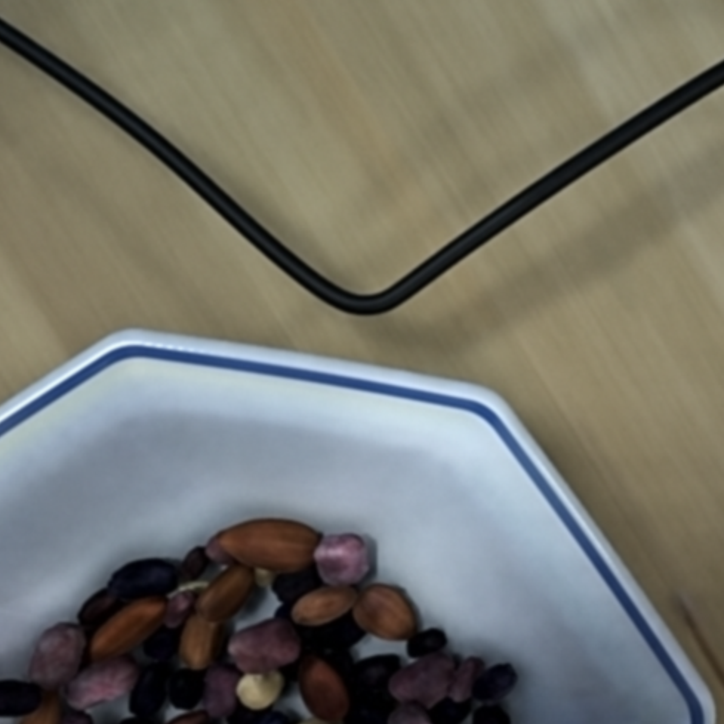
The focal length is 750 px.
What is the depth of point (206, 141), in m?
0.18
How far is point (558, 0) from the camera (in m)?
0.18
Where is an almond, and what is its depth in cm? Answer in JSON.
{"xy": [319, 698], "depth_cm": 16.7}
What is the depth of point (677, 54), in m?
0.18
